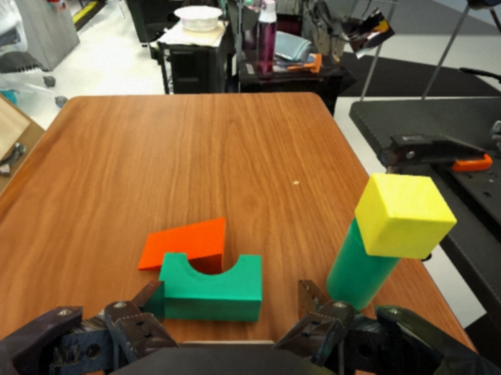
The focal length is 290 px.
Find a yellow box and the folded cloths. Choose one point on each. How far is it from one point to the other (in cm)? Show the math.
Yellow box: pixel (414, 205), depth ≈ 12.9 cm
Folded cloths: pixel (294, 51), depth ≈ 122.1 cm
Gap across the image ≈ 60.1 cm
Depth gap = 122.1 - 12.9 = 109.2 cm
Total distance = √(gap across the image² + depth gap²) = √(60.1² + 109.2²) = 124.6 cm
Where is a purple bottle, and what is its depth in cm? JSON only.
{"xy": [263, 33], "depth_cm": 110.0}
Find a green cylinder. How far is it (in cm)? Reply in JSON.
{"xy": [370, 273], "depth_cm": 15.7}
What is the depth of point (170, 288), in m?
0.164
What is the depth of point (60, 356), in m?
0.106
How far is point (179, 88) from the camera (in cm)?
130.4
